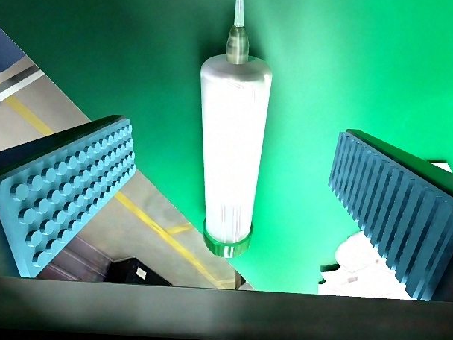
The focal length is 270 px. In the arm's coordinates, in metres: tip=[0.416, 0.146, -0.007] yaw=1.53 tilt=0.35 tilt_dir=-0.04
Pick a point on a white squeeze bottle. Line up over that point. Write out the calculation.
White squeeze bottle: at (223, 97)
Where the gripper would land: (237, 92)
Offset right in the image ~ -0.008 m
Offset up in the image ~ -0.004 m
Image right, in the arm's axes = (cos(yaw), sin(yaw)) = (cos(1.53), sin(1.53)) = (0.041, 0.999)
Image up, in the arm's axes = (-sin(yaw), cos(yaw)) = (-0.999, 0.041)
Move = offset right * image right + offset up * image up = -0.008 * (0.041, 0.999) + (-0.004) * (-0.999, 0.041) = (0.004, -0.008) m
Goal = tip + move = (0.416, 0.146) + (0.004, -0.008) = (0.420, 0.138) m
Length of the move = sqrt(0.004**2 + (-0.008)**2) = 0.009 m
Already lined up (within 0.02 m)? 0.009 < 0.02, so yes
